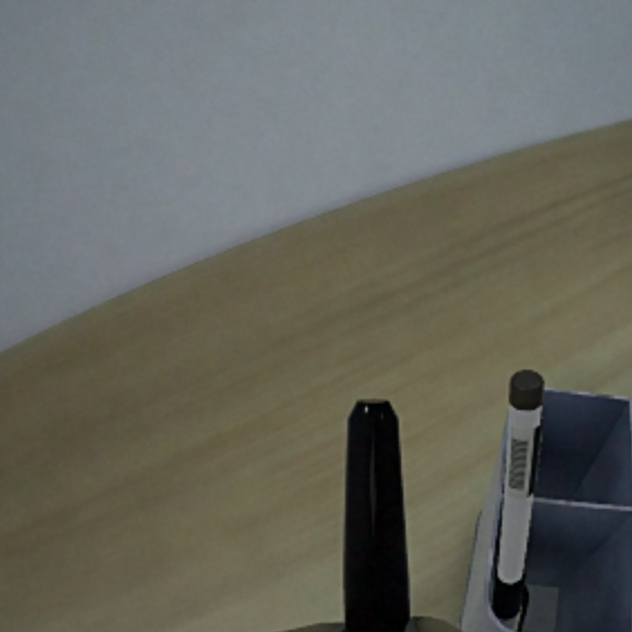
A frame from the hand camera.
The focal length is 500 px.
<question>depth of the spot at pixel column 547, row 395</question>
<answer>15 centimetres</answer>
<question>depth of the spot at pixel column 595, row 619</question>
<answer>12 centimetres</answer>
<question>depth of the white pen near column 509, row 610</question>
<answer>14 centimetres</answer>
<question>depth of the spot at pixel column 563, row 512</question>
<answer>12 centimetres</answer>
<question>depth of the spot at pixel column 606, row 440</question>
<answer>16 centimetres</answer>
